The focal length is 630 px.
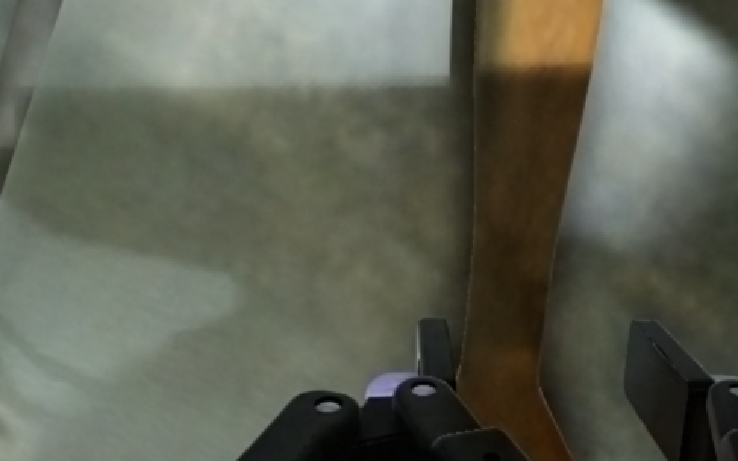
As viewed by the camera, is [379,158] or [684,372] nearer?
[684,372]

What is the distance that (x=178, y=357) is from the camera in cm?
22.7

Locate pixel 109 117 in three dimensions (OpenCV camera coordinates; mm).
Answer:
(-75, -33, 186)

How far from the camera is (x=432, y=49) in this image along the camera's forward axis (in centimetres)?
16.2

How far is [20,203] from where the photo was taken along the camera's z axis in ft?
0.67

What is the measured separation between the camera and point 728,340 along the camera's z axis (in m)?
0.18

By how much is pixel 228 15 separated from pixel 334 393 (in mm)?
103

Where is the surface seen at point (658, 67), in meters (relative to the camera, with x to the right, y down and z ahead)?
(0.071, -0.040, 0.154)

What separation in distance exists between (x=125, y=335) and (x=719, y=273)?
195 millimetres

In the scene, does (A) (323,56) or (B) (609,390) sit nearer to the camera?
(A) (323,56)

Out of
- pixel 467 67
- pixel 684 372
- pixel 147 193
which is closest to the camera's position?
pixel 684 372

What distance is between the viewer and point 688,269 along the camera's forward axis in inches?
6.97

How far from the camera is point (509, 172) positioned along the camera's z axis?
15.4 cm

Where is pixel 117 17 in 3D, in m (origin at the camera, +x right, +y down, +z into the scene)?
(-0.067, -0.057, 0.172)

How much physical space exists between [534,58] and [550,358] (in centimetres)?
10.2

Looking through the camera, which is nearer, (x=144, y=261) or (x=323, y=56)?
(x=323, y=56)

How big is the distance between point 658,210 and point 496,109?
5.9cm

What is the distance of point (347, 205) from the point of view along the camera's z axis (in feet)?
0.61

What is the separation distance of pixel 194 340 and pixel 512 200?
0.13 meters

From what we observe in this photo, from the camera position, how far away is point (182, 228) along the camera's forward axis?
0.20m

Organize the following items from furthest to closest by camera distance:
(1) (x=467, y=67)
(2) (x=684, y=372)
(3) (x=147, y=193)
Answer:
1. (3) (x=147, y=193)
2. (1) (x=467, y=67)
3. (2) (x=684, y=372)

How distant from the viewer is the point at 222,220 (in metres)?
0.20

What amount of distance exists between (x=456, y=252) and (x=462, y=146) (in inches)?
1.32
